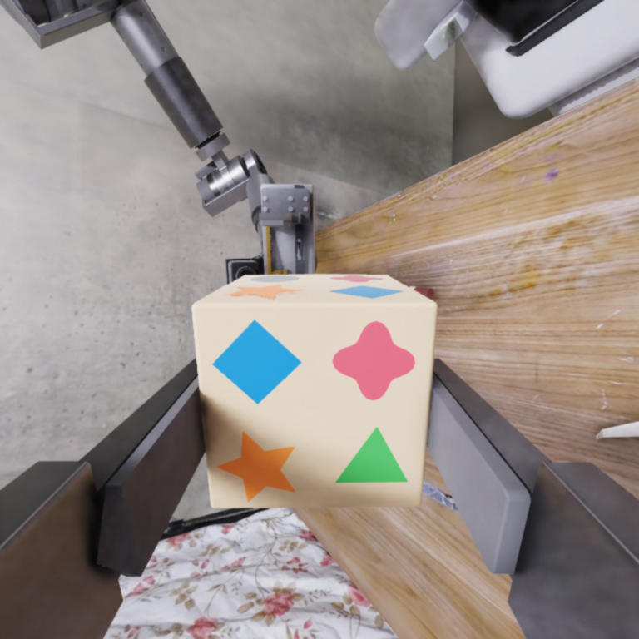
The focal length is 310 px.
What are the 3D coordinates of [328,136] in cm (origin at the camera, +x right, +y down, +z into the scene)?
(3.1, -64.3, 109.8)

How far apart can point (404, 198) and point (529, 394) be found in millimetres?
346

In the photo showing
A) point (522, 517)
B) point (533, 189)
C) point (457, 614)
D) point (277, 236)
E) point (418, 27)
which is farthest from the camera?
point (418, 27)

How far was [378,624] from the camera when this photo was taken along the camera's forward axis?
0.540 metres

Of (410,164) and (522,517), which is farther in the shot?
(410,164)

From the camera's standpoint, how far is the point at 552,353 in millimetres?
331

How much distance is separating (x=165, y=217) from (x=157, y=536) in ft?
3.086

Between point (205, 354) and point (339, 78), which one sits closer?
point (205, 354)

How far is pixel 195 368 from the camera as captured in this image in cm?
7.5

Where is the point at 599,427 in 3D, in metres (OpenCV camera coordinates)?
(0.267, 0.103, 0.297)

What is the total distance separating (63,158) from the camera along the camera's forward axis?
0.735 m

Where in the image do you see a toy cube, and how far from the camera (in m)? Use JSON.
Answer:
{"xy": [329, 418], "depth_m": 0.066}

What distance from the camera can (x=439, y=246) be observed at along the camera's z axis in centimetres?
45.8

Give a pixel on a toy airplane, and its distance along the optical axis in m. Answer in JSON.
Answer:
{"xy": [630, 429], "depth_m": 0.268}

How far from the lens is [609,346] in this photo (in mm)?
292

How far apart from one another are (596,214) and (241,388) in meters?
0.388

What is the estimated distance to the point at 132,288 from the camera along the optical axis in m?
0.811

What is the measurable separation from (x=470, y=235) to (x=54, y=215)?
0.888 meters

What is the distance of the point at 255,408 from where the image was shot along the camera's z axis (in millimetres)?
66
